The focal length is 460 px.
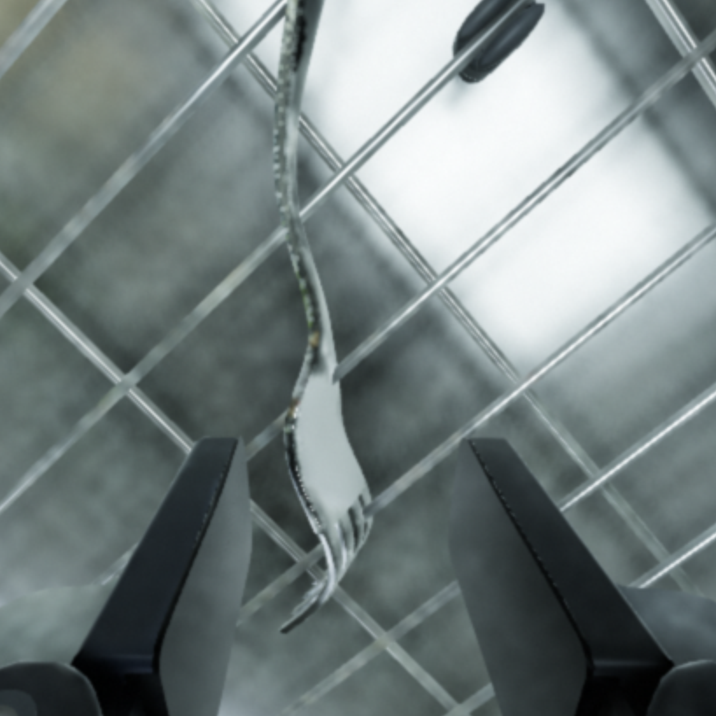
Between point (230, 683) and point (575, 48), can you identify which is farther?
point (230, 683)

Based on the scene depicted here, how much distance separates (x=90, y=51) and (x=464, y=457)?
11.5 centimetres

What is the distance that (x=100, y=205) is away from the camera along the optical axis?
0.281 feet

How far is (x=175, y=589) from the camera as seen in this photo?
38 millimetres

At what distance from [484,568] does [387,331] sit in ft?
0.157

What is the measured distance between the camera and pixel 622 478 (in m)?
0.120

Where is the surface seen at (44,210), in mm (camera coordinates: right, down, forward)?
(-74, -34, 107)

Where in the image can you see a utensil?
[324, 445]

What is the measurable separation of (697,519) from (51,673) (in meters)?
0.144

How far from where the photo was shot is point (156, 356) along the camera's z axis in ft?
0.294

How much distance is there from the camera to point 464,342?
11.4 cm

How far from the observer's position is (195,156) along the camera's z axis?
0.106 metres

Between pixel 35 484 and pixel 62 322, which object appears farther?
pixel 35 484

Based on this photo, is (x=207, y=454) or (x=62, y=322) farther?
(x=62, y=322)

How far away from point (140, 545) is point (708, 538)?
0.116 m

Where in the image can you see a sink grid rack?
(506, 25)

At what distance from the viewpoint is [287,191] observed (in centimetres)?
8.5

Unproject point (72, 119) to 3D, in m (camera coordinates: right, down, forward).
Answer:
(-0.065, -0.053, 0.104)

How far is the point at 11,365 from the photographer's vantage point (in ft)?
0.368
